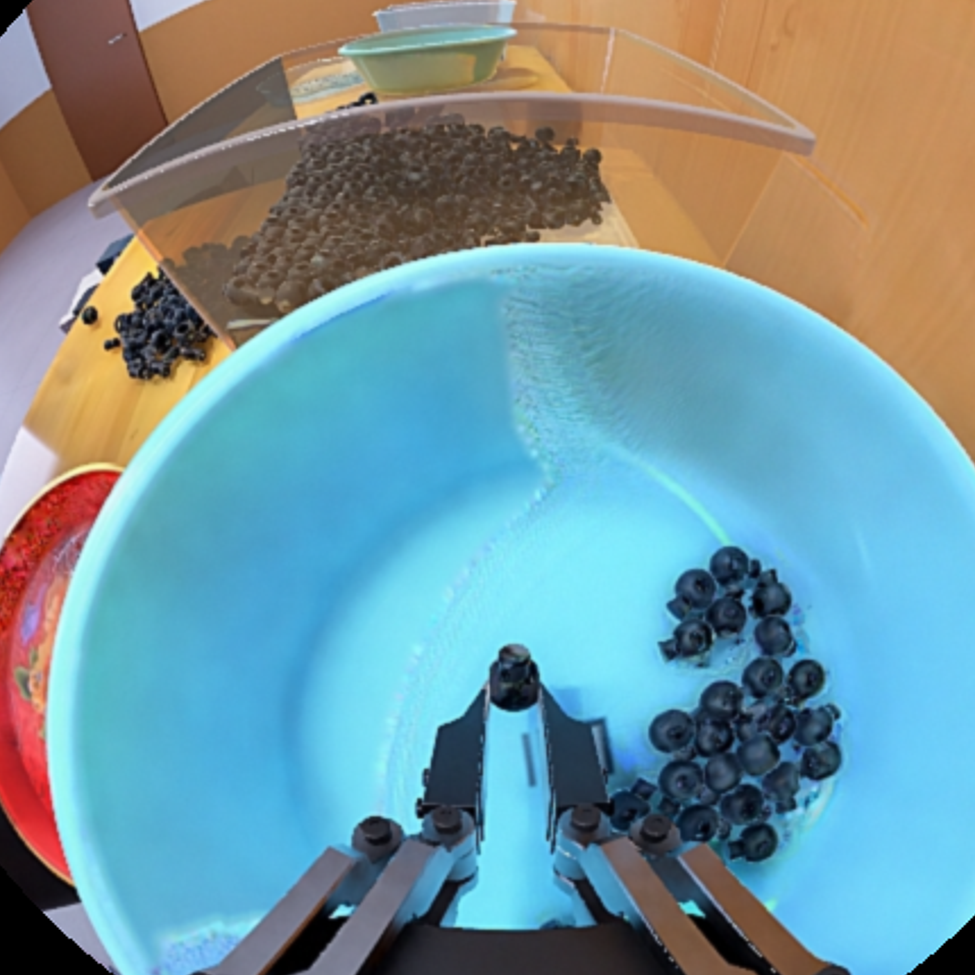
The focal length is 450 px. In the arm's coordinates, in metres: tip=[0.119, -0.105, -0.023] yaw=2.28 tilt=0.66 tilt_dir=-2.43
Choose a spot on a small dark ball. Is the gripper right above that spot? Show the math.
Small dark ball: pixel (690, 654)
Where the gripper would land: (512, 680)
Error right in the picture ≈ 0.066 m
Error up in the picture ≈ 0.006 m
Picture right, in the arm's axes = (cos(yaw), sin(yaw)) = (cos(2.28), sin(2.28)) = (-0.651, 0.759)
Picture up, in the arm's axes = (-sin(yaw), cos(yaw)) = (-0.759, -0.651)
Move = error right × picture right + error up × picture up = 0.066 × (-0.651, 0.759) + 0.006 × (-0.759, -0.651) = (-0.048, 0.046) m
Target = tip + move = (0.119, -0.105) + (-0.048, 0.046) = (0.071, -0.059) m
Length of the move = √((-0.048)² + 0.046²) = 0.066 m
Lined up (within 0.02 m)? 0.066 ≥ 0.02, so no
